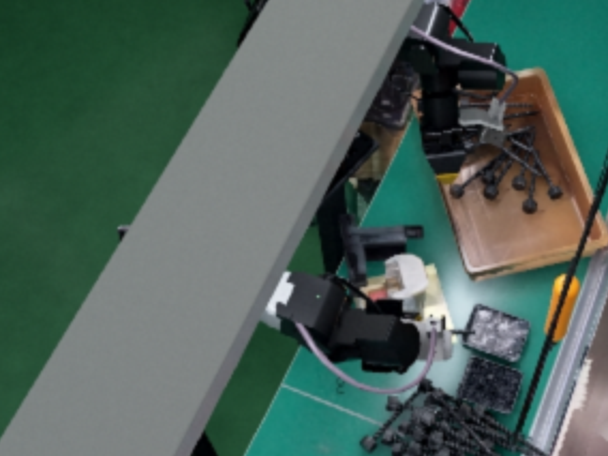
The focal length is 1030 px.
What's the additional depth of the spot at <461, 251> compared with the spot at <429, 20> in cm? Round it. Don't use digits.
Twenty-six centimetres
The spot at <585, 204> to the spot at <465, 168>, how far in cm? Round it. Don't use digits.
Twenty-three centimetres
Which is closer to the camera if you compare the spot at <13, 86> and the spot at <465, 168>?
The spot at <465, 168>
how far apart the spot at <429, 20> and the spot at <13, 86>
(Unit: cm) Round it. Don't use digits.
One hundred eighty centimetres
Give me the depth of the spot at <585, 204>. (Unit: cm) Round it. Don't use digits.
One hundred seventy-six centimetres
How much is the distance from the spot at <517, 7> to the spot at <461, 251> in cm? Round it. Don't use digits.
Sixty-one centimetres
